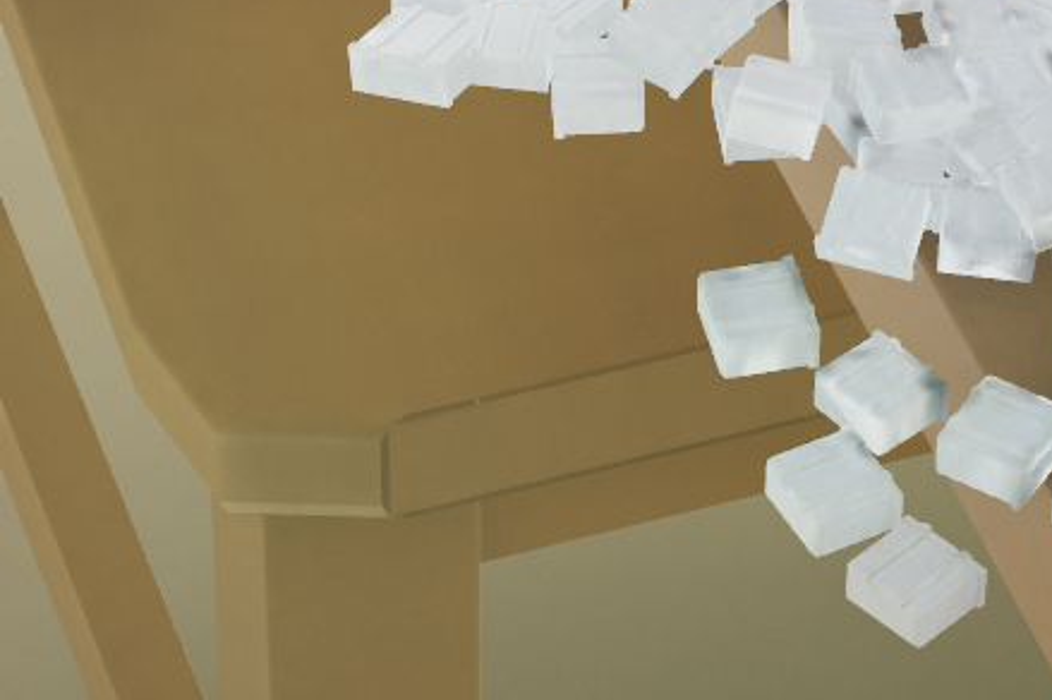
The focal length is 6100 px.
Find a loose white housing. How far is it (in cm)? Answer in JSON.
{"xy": [899, 586], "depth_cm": 56.3}
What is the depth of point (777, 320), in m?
0.589
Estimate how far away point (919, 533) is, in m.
0.568
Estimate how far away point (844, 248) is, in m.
0.594
